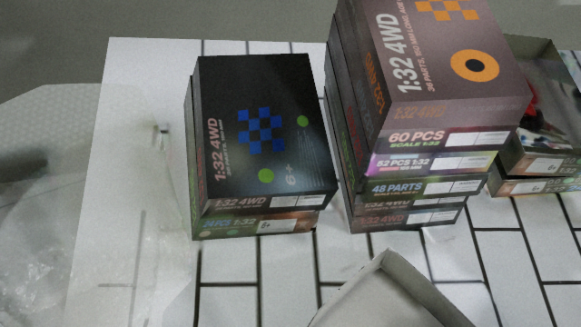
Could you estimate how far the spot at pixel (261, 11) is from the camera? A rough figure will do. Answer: 120 cm
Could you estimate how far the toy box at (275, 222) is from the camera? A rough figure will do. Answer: 65 cm
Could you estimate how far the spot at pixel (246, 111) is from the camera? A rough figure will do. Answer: 66 cm
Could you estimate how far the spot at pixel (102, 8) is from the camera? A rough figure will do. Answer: 110 cm
